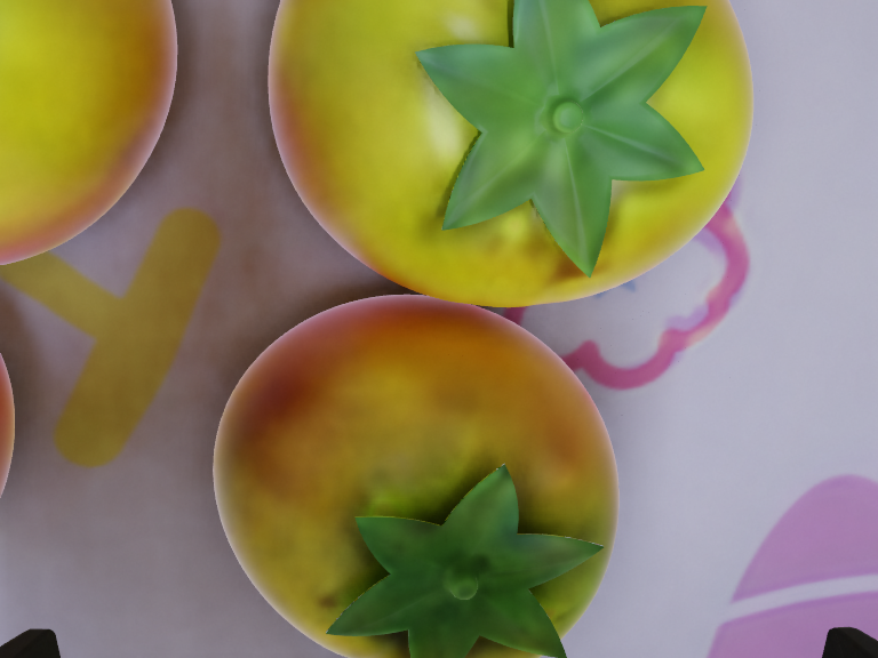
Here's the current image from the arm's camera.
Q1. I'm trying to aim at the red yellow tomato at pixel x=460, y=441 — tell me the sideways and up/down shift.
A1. right by 0.1 inches / up by 0.4 inches

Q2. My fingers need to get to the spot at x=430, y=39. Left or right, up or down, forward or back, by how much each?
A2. left by 0.0 inches / up by 2.8 inches / forward by 1.3 inches

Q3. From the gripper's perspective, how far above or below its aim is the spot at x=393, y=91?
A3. up by 2.5 inches

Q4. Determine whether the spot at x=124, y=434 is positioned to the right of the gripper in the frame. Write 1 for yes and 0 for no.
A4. 0

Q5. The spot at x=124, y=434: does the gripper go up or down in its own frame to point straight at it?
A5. down

